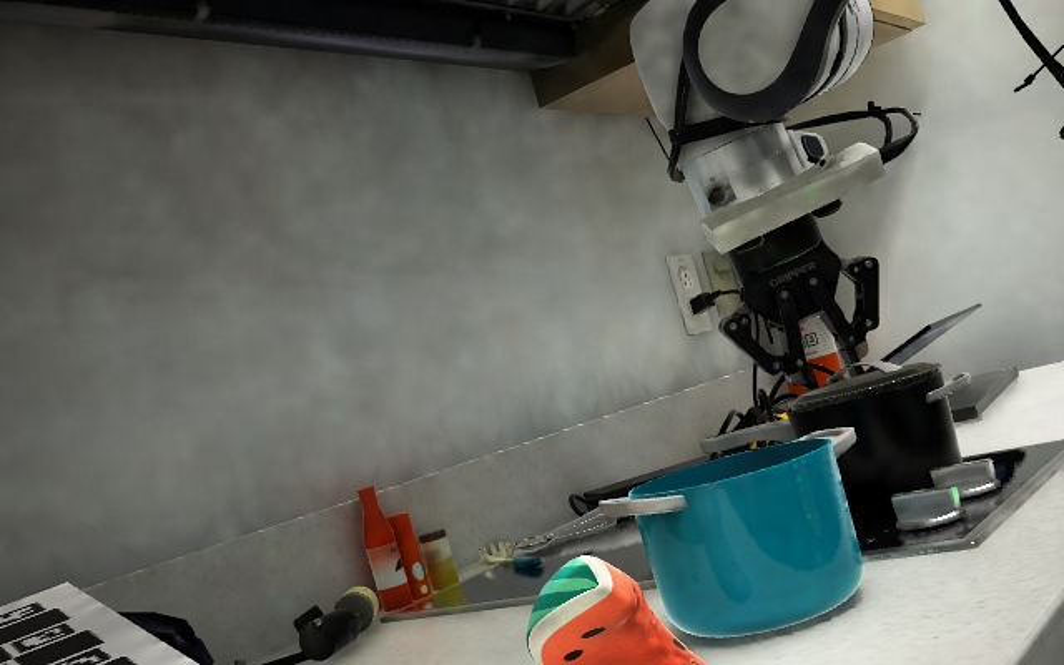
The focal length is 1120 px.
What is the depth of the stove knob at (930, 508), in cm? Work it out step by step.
True span ~ 3.9 cm
Endpoints: (896, 514), (960, 503)
Span in the image = sqrt((960 - 896)**2 + (514 - 503)**2) = 65 px
Distance from the camera = focal length * true span / span in the image = 1120 * 3.9 / 65 = 67.2 cm
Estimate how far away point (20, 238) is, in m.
0.839
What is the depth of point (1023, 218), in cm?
157.0
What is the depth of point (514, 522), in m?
1.154
